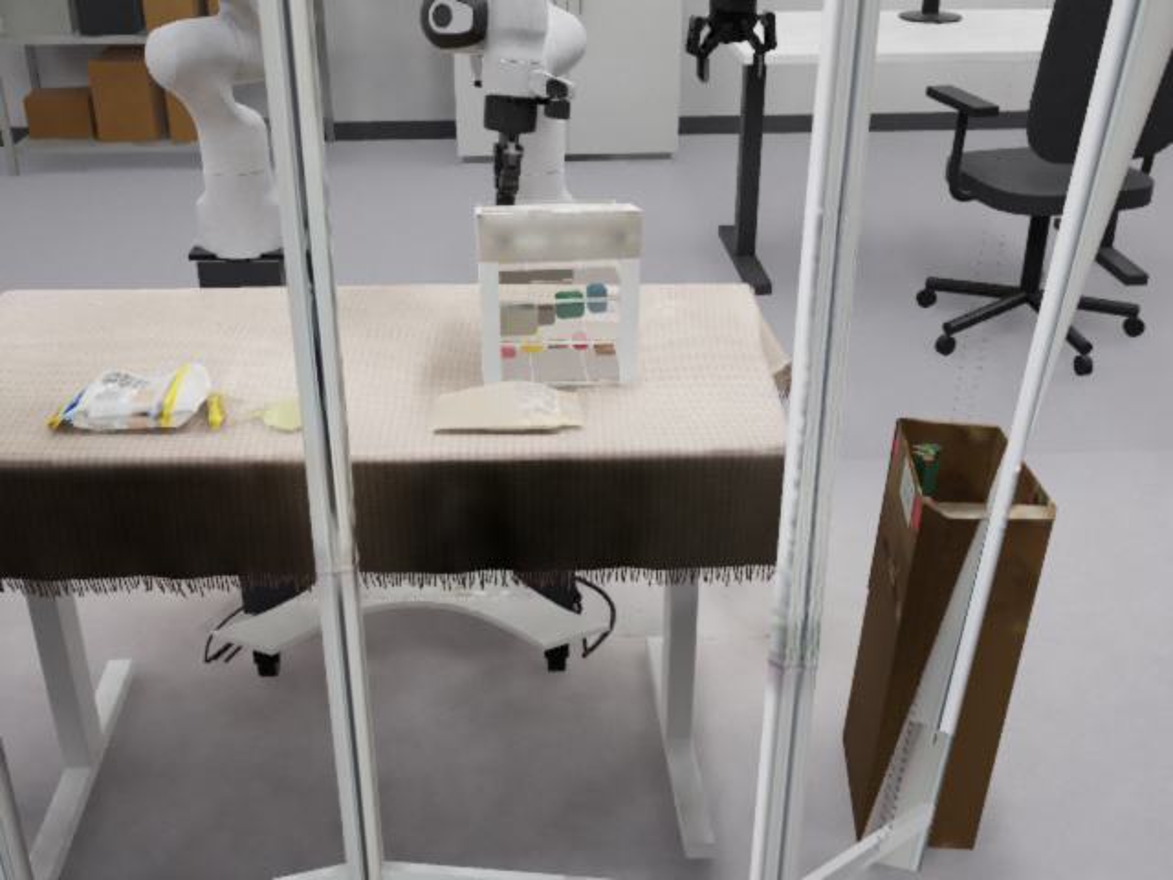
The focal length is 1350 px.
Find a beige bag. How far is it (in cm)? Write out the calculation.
Pixel: (455, 407)
Opposite edges: (434, 406), (578, 404)
Size in the image = sqrt((578 - 434)**2 + (406 - 404)**2) = 144 px
Real size ~ 18.9 cm
Distance from the camera = focal length * real size / size in the image = 1350 * 18.9 / 144 = 177.2 cm
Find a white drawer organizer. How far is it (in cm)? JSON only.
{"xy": [515, 248], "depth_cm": 173.5}
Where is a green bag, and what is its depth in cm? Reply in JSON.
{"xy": [275, 417], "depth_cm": 172.5}
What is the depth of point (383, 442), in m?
1.681
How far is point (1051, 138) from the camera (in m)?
3.374
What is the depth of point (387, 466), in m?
1.660
